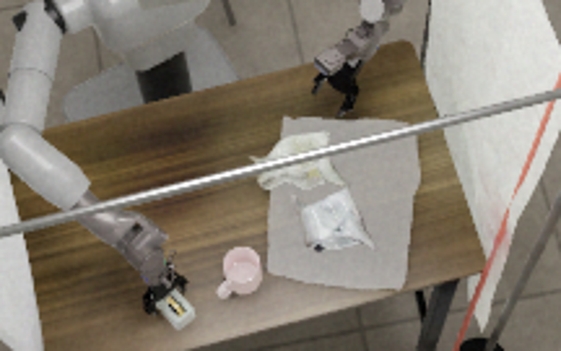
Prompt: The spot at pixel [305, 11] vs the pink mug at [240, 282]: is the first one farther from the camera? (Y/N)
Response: Y

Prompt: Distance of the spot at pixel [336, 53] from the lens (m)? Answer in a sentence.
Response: The range from the camera to the spot at pixel [336, 53] is 2.7 m.

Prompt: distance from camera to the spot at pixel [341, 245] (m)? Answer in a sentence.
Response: Looking through the camera, the spot at pixel [341, 245] is about 3.0 m away.

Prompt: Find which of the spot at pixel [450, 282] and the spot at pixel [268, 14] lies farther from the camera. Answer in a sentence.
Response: Of the spot at pixel [450, 282] and the spot at pixel [268, 14], the one sitting further away is the spot at pixel [268, 14].

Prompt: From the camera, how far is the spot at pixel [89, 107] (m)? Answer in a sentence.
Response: Seen from the camera, the spot at pixel [89, 107] lies at a depth of 3.7 m.

